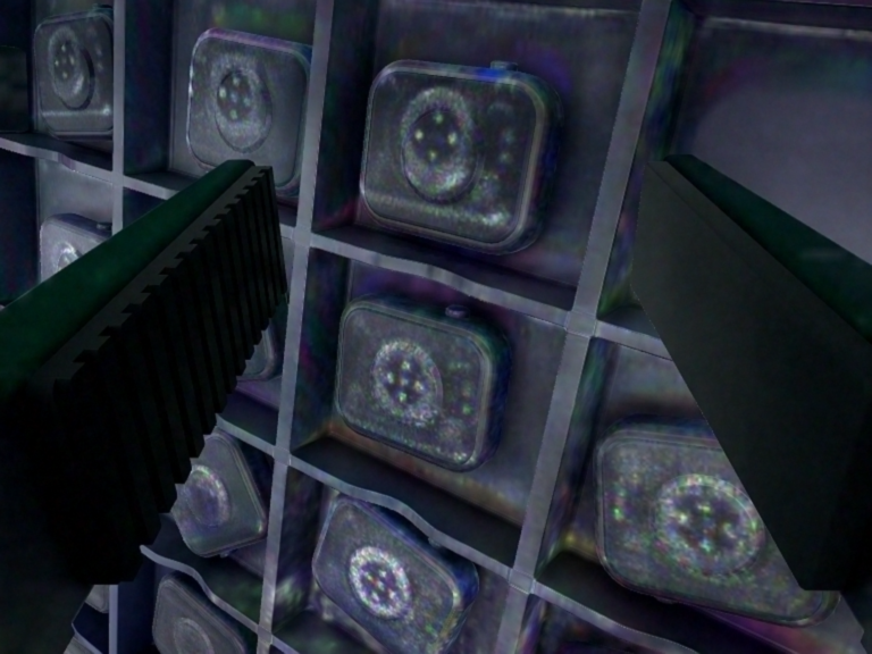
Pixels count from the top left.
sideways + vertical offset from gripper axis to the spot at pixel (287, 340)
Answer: Left: 4.5 cm / down: 5.2 cm
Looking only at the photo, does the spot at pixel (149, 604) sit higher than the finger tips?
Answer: No
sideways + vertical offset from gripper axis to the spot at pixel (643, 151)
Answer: Right: 3.5 cm / up: 0.5 cm
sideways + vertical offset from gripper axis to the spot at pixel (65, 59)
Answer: Left: 12.5 cm / up: 1.1 cm
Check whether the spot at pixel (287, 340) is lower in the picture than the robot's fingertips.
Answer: Yes
